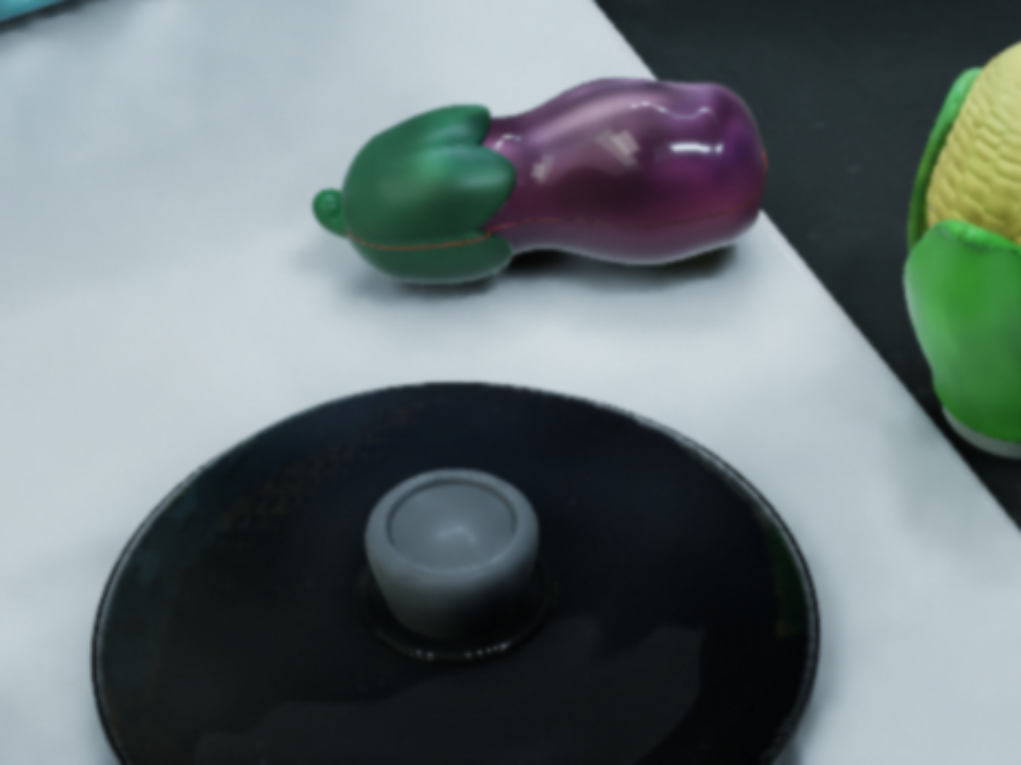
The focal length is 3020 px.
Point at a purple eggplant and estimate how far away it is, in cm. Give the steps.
Pixel: (628, 184)
Endpoints: (313, 201), (764, 158)
Size in pixels = √((764 - 313)² + (201 - 158)²) = 453 px
Real size ≈ 8.2 cm
Depth = focal length · real size / size in pixels = 3020 · 8.2 / 453 = 54.7 cm
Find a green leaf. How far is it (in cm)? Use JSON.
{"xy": [963, 307], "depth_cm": 49.6}
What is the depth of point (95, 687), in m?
0.475
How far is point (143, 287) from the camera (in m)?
0.559
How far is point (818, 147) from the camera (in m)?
0.598
